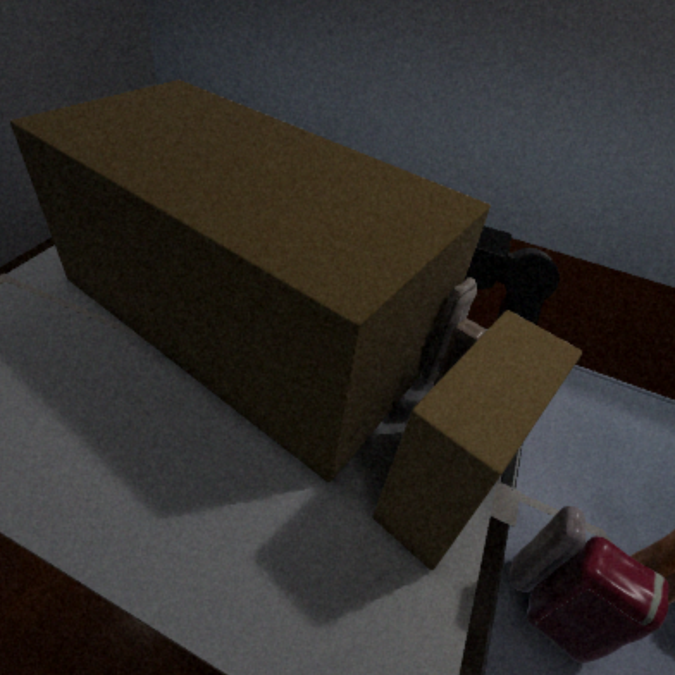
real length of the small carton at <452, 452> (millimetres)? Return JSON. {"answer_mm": 292}
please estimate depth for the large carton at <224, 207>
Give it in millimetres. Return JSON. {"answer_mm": 538}
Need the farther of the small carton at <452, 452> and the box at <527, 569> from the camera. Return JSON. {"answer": "box"}
